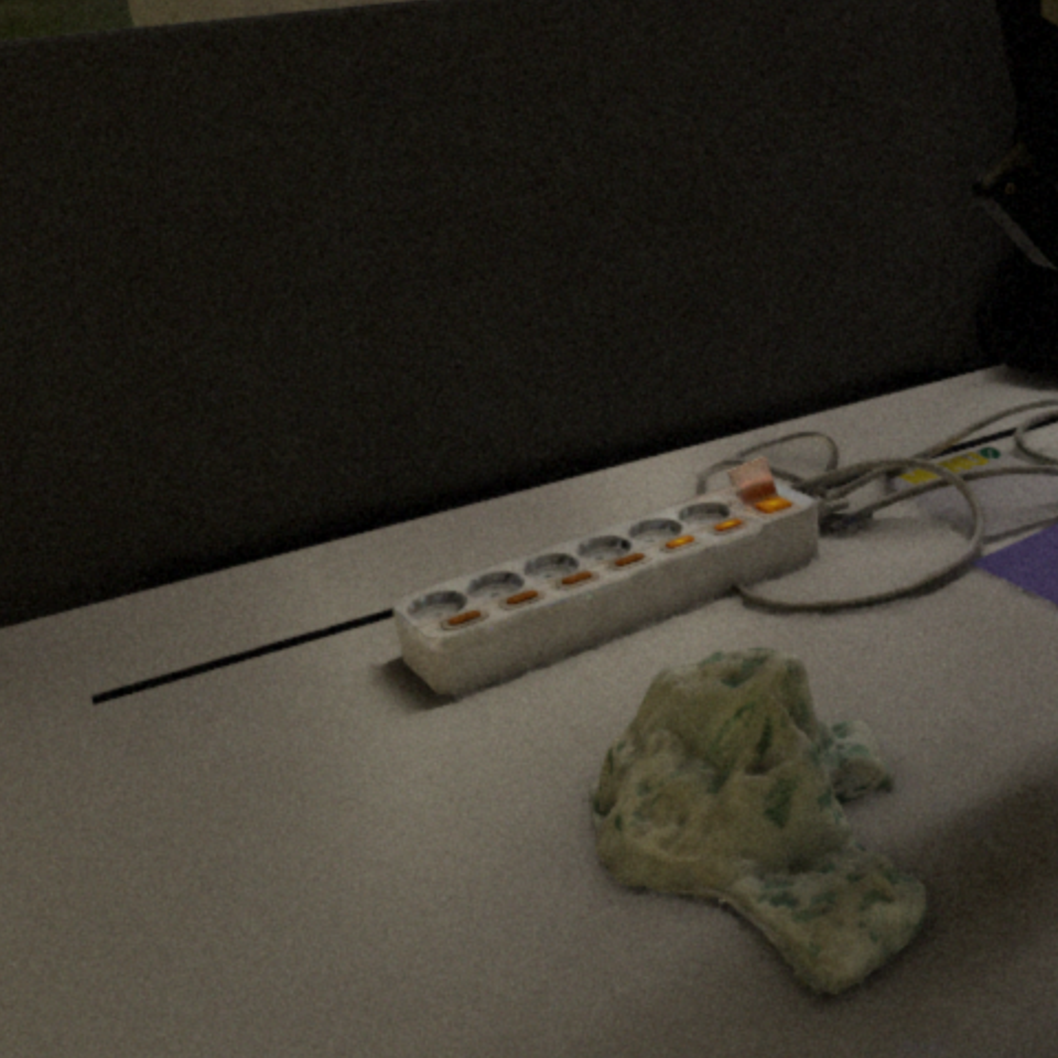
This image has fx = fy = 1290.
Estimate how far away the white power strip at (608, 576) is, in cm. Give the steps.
True size ≈ 31.1 cm
Endpoints: (403, 655), (812, 498)
Apparent size = √((812 - 403)² + (655 - 498)²) = 438 px
Distance from the camera = focal length × true size / apparent size = 1290 × 31.1 / 438 = 91.6 cm
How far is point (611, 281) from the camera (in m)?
1.10
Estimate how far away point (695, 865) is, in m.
0.62
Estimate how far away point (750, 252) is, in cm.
115.0
